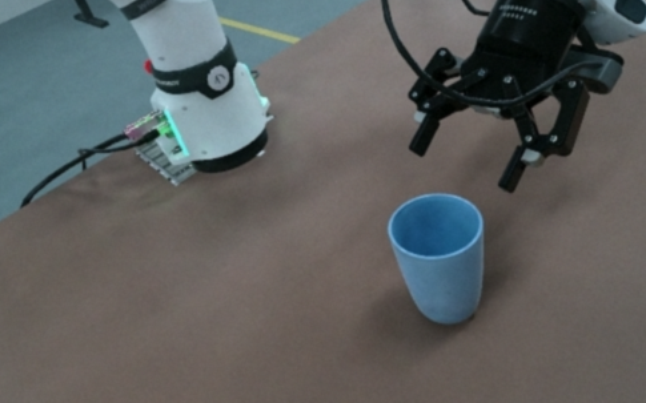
Q: I want to know how far point (289, 56) is from the camera.
A: 41.8 inches.
Q: Could you estimate how far the blue cup seen at (437, 282) is from the camera?
A: 18.4 inches.
Q: Which lies at a shorter distance from the camera: point (354, 160) or point (341, 393)?
A: Point (341, 393).
Q: how far away is point (446, 43) from the camera in this shot
A: 37.0 inches.
Q: How far apart, point to point, are point (446, 43) and the blue cup seen at (437, 282)?
A: 23.5 inches.
Q: How far is point (536, 177) located from point (289, 56)?
A: 23.0 inches.
Q: Find the distance between point (536, 177) and the camera.
A: 25.2 inches.
